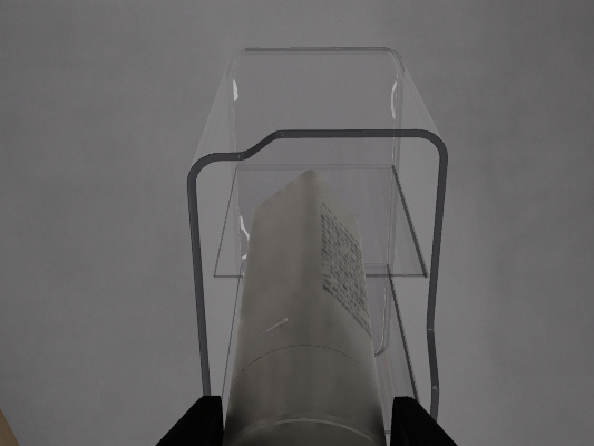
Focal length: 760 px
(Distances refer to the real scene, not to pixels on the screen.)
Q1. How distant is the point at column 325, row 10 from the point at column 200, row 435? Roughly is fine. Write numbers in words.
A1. nineteen centimetres

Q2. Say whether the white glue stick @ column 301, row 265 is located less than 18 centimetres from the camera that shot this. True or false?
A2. true

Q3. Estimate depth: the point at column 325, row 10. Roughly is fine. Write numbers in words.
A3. twenty-five centimetres

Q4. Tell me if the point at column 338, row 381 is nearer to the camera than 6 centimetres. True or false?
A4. false

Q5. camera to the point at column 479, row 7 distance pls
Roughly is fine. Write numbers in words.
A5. twenty-five centimetres

